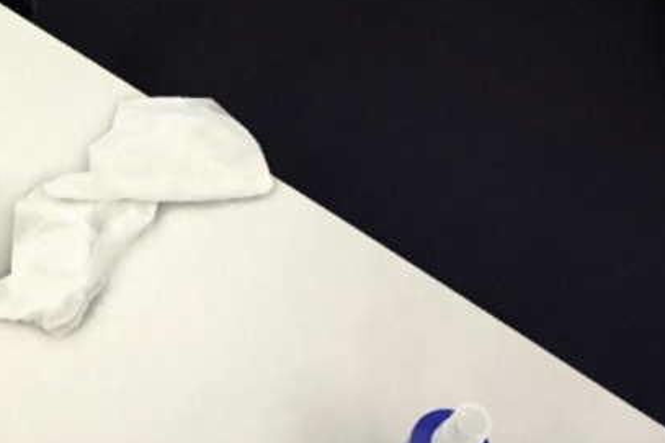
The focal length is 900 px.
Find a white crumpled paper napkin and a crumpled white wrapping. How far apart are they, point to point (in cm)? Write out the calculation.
White crumpled paper napkin: pixel (53, 262), depth ≈ 75.4 cm
Crumpled white wrapping: pixel (193, 139), depth ≈ 83.6 cm
Offset in the image plane ≈ 15.4 cm
Depth offset = 83.6 − 75.4 = 8.2 cm
Distance = √(offset in the image plane² + depth offset²) = √(15.4² + 8.2²) = 17.4 cm
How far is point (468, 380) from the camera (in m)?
0.73
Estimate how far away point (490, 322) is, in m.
0.76
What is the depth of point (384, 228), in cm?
167.7
